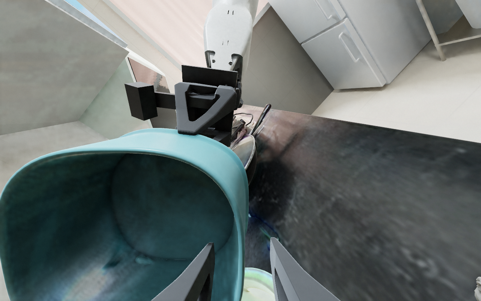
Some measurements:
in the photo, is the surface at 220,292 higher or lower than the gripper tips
lower

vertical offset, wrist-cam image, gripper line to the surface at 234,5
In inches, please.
up 10.4

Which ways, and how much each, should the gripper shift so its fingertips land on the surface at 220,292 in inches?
left 0.6 / down 1.8 / forward 0.3

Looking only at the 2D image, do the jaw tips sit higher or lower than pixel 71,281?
higher

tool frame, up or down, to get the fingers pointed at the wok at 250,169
down

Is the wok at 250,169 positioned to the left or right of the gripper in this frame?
right

